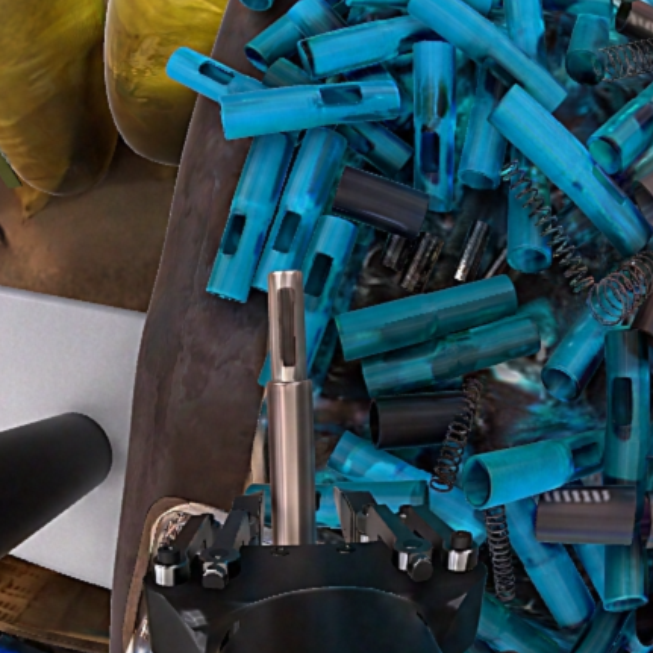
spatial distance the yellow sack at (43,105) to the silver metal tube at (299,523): 76.5 centimetres
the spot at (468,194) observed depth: 31.7 centimetres
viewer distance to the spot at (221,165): 31.8 centimetres
